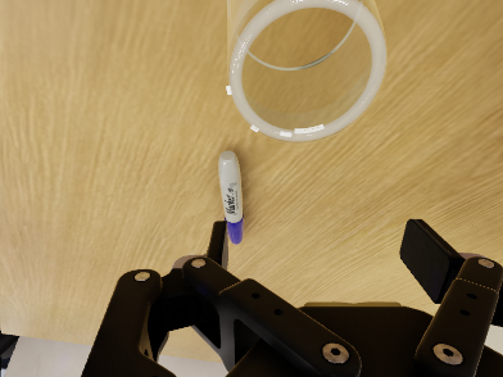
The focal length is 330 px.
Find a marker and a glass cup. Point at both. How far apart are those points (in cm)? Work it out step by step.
Marker: at (234, 226), depth ~ 35.3 cm
Glass cup: at (332, 68), depth ~ 14.6 cm
Gap across the image ~ 8.2 cm
Depth gap = 35.3 - 14.6 = 20.7 cm
Distance = sqrt(gap across the image**2 + depth gap**2) = sqrt(8.2**2 + 20.7**2) = 22.3 cm
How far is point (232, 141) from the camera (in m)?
0.29
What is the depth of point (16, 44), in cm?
22.1
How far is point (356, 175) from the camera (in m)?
0.32
